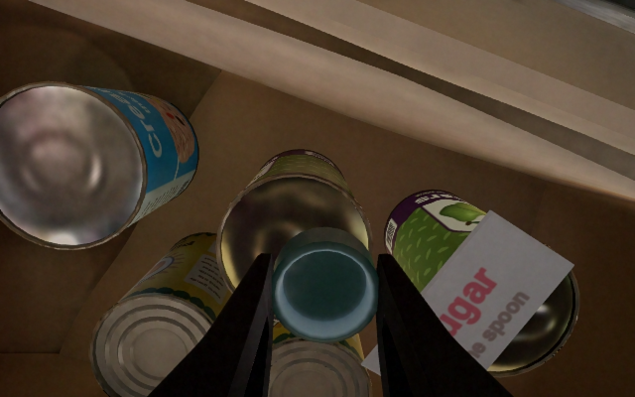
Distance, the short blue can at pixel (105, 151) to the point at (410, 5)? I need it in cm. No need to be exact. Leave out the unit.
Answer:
14
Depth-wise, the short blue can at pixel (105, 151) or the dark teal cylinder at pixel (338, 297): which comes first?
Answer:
dark teal cylinder
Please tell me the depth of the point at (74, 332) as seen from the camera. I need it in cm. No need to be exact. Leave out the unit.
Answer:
27
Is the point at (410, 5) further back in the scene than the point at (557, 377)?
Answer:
no
